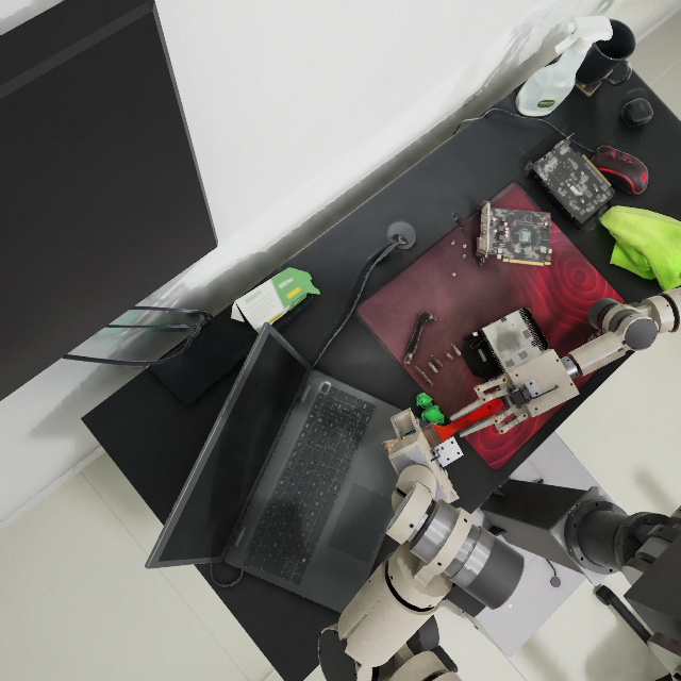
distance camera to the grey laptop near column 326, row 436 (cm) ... 97.2
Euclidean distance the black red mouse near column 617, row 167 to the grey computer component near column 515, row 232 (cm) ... 26.6
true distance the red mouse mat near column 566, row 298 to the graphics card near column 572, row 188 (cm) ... 22.4
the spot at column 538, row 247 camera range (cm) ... 110.6
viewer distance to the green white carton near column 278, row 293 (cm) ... 96.4
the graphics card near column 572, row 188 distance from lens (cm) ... 110.9
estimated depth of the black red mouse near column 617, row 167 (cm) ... 113.7
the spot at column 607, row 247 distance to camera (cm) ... 113.4
